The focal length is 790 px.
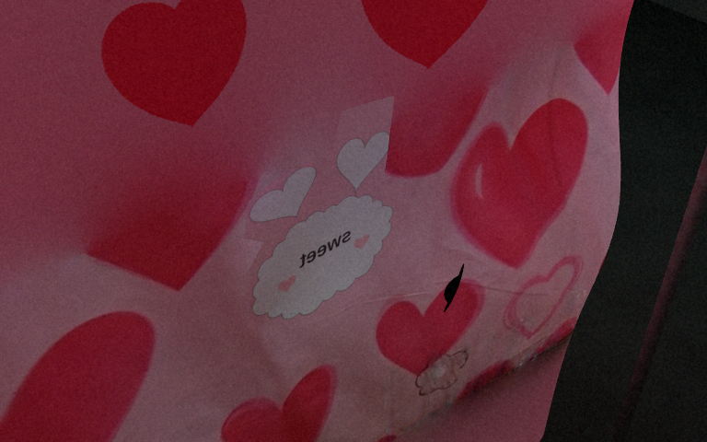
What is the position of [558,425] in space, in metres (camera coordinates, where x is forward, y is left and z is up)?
(2.009, -0.521, -0.521)

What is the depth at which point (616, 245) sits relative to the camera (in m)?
2.54

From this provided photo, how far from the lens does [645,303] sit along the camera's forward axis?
2.34 metres

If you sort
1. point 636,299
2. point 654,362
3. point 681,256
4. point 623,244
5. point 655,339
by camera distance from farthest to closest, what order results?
point 623,244 > point 636,299 > point 654,362 > point 655,339 > point 681,256

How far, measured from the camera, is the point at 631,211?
8.763ft

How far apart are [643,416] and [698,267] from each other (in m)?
0.65

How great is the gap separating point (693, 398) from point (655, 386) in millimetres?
96

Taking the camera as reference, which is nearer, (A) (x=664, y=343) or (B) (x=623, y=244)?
(A) (x=664, y=343)

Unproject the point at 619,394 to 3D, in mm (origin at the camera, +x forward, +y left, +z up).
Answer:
(2082, -700, -458)

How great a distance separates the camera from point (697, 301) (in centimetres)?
234.0

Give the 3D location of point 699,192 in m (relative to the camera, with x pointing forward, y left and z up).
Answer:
(1.141, -0.500, 0.041)

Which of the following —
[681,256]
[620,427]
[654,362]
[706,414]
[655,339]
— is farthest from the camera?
[654,362]

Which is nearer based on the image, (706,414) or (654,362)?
(706,414)

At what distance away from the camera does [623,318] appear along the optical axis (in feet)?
7.52

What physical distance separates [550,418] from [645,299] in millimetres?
557

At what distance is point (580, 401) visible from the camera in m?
2.06

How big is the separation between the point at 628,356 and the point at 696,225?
1.10 meters

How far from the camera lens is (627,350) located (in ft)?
7.21

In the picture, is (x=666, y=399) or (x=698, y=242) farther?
(x=698, y=242)

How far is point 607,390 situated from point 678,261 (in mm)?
965

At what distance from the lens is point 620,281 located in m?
2.41

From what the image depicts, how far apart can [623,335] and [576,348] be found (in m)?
0.15

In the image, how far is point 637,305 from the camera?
91.80 inches
